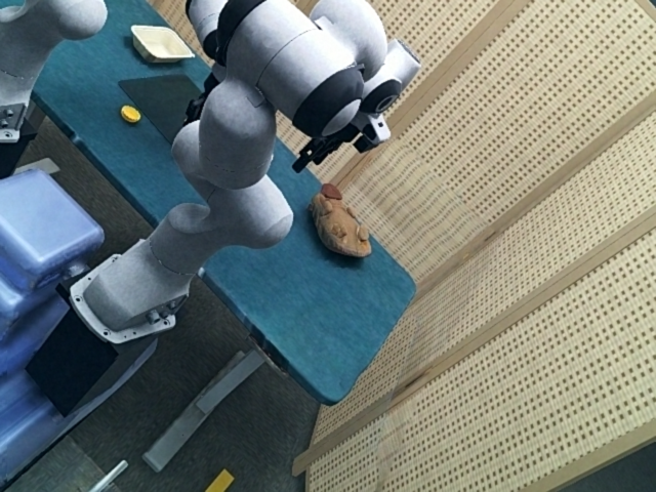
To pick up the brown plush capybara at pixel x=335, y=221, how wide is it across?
About 0.4 feet
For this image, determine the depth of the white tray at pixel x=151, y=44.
About 6.4 feet
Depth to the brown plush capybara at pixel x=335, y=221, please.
About 5.9 feet
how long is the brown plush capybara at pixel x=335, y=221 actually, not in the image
About 0.7 feet
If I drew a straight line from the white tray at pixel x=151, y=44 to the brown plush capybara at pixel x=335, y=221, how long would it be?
About 2.6 feet
